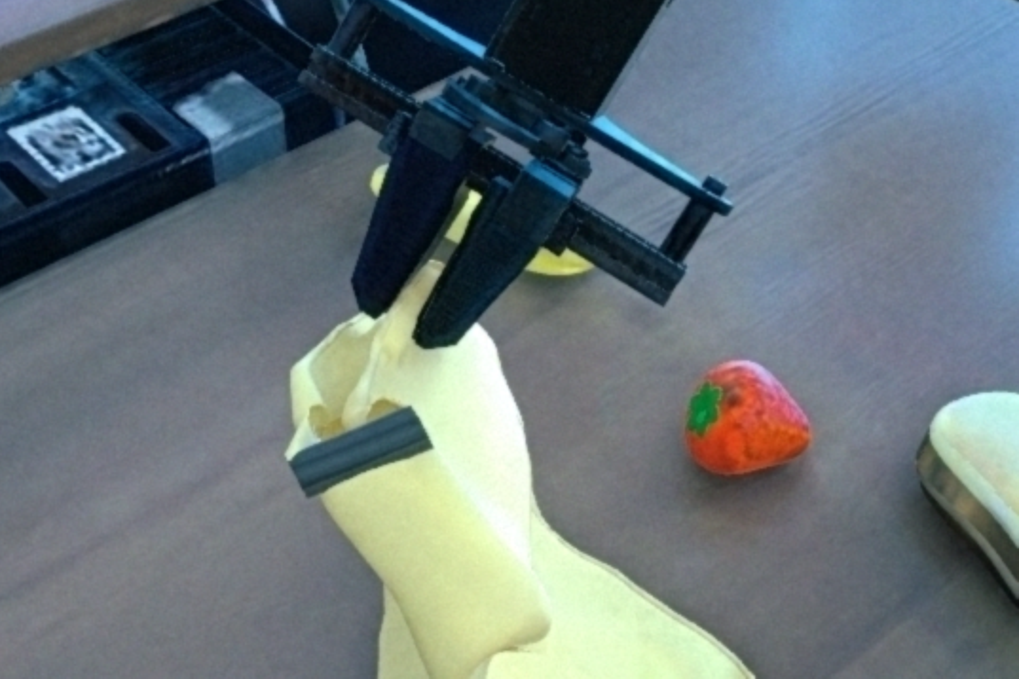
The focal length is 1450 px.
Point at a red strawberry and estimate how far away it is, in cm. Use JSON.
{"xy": [727, 412], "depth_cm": 48.4}
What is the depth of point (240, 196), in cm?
62.5
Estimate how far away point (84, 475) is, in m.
0.51
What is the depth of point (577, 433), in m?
0.52
